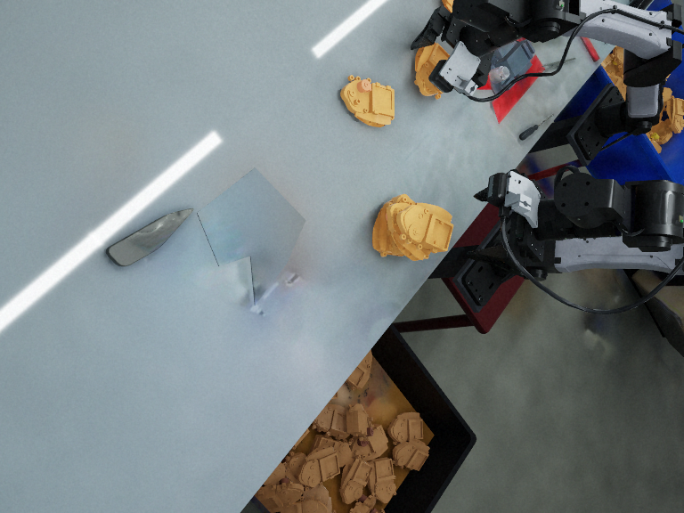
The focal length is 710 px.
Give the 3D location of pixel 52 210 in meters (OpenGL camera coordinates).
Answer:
(-0.358, 0.057, -0.874)

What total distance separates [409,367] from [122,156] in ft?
2.984

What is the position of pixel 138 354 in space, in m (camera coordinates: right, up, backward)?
(-0.266, -0.127, -0.924)

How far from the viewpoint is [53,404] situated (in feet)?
2.820

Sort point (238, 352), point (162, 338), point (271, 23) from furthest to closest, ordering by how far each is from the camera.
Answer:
point (271, 23) → point (238, 352) → point (162, 338)

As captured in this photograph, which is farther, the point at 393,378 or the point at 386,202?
the point at 393,378

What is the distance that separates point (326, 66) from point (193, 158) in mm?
287

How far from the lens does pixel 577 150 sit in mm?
1496

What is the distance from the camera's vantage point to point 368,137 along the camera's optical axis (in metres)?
1.173

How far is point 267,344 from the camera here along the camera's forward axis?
1.036m

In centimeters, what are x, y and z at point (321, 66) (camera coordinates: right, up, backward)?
(-3.2, 30.3, -112.8)

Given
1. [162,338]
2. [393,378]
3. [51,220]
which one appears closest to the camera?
[51,220]

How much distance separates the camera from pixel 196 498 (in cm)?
95.6

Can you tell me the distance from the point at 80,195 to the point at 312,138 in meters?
0.370

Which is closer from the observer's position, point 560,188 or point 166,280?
point 560,188

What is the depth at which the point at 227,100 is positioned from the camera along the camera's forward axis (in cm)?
102.6

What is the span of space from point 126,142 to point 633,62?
32.54 inches

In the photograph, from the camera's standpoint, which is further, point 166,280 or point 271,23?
point 271,23

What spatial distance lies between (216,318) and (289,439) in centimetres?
21.5

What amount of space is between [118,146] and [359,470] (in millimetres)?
926

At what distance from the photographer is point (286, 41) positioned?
1.092 metres

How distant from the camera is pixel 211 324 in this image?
3.237ft

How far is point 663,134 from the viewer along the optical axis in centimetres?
203.4
